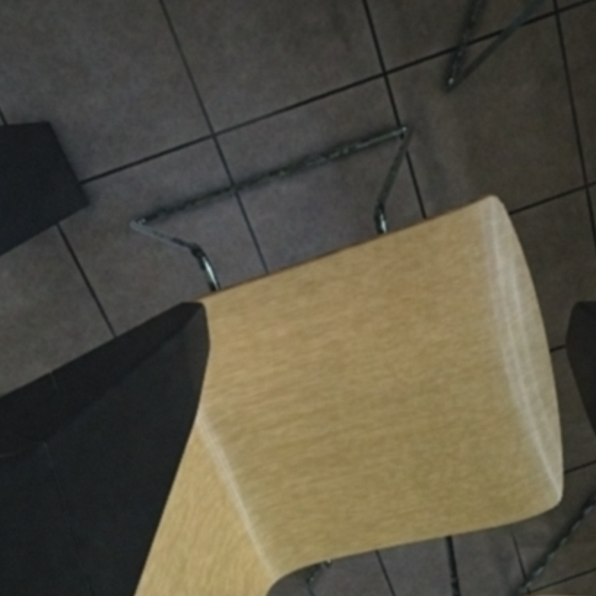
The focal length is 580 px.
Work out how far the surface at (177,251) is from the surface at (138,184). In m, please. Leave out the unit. 0.129
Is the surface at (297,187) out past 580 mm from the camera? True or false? True
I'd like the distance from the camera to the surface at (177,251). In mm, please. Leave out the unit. 1022
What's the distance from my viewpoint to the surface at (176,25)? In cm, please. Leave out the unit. 91.2
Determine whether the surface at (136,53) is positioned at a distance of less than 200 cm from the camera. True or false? True
